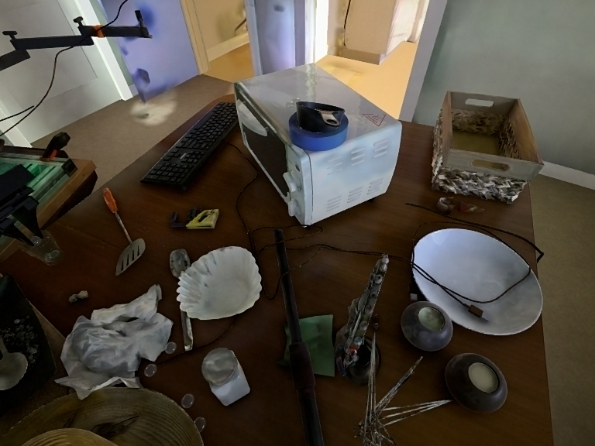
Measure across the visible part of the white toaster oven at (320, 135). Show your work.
True span ≈ 32.8 cm
Edge pixels: (255, 160), (384, 111)
Apparent span = √((384 − 255)² + (160 − 111)²) = 138 px
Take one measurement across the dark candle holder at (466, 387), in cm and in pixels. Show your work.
True span ≈ 7.3 cm
Edge pixels: (457, 401), (494, 364)
Apparent span = √((494 − 457)² + (401 − 364)²) = 52 px
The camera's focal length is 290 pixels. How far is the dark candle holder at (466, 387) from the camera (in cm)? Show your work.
Depth = focal length × true span ÷ apparent span = 290 × 7.3 ÷ 52 = 40.7 cm
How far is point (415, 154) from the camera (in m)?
0.836
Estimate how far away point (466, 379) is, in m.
0.405
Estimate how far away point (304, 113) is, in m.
0.490
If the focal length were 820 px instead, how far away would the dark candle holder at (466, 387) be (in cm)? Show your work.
Depth = focal length × true span ÷ apparent span = 820 × 7.3 ÷ 52 = 115.1 cm
